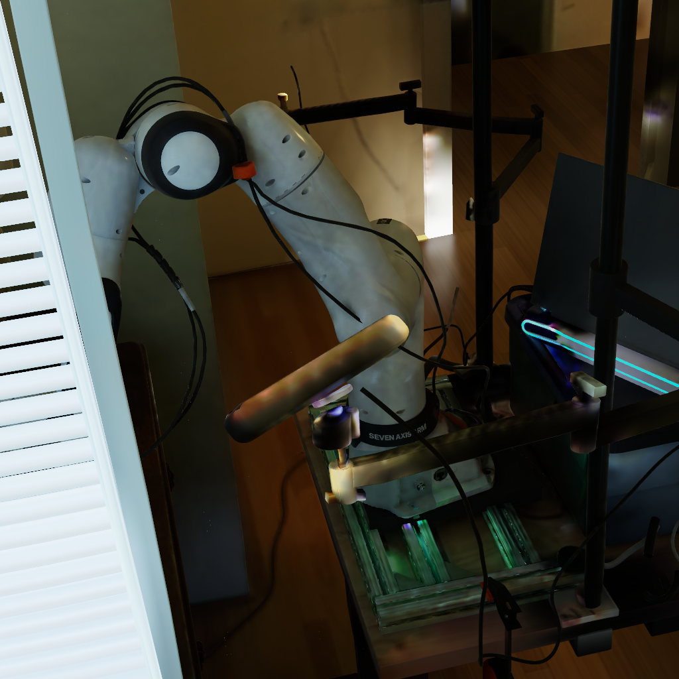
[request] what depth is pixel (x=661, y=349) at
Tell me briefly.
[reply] It's 1.69m away.
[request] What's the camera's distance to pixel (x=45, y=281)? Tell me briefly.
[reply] That's 1.46m.
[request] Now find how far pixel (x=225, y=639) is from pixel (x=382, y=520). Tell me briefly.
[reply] My estimate is 1.12m.
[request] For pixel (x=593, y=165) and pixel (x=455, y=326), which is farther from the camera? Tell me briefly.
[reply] Farther: pixel (x=455, y=326)
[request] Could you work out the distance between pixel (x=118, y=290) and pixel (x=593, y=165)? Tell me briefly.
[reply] About 0.70m.
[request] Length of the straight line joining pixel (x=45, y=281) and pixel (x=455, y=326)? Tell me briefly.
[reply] I'd say 0.86m.
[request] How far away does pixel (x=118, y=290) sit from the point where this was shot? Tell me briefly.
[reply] 1.46m, roughly.
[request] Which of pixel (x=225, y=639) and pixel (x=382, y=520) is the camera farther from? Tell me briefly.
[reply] It would be pixel (x=225, y=639).
